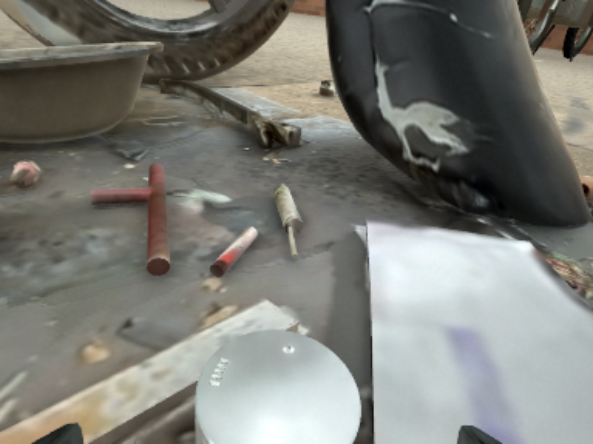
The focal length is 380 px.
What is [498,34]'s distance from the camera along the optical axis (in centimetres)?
33.5

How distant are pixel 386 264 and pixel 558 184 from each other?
0.708ft

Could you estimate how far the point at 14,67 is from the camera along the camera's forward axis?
0.301 m

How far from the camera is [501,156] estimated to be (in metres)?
0.343

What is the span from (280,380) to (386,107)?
0.893ft

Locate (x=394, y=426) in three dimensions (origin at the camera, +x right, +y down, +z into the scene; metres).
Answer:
(0.042, 0.088, 0.166)

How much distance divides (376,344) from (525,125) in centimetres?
26.9

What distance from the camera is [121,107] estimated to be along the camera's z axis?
421 millimetres

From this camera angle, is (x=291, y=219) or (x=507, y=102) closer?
(x=291, y=219)

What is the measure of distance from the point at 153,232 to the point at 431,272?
0.193m

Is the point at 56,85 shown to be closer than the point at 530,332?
No

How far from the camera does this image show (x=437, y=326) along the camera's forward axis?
224 millimetres

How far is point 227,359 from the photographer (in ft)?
0.432

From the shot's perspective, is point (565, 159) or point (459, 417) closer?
point (459, 417)

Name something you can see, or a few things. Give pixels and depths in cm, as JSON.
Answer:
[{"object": "long metal bar", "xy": [263, 127], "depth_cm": 45.8}, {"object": "bowl", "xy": [94, 77], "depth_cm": 36.3}, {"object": "red white stick", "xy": [250, 235], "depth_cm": 27.3}, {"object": "black motorcycle seat", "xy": [477, 85], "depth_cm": 32.9}]

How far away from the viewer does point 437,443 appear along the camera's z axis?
0.162m

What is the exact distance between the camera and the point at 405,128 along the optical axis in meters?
0.337

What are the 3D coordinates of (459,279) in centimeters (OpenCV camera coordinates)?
(11.2, 4.0, 26.7)
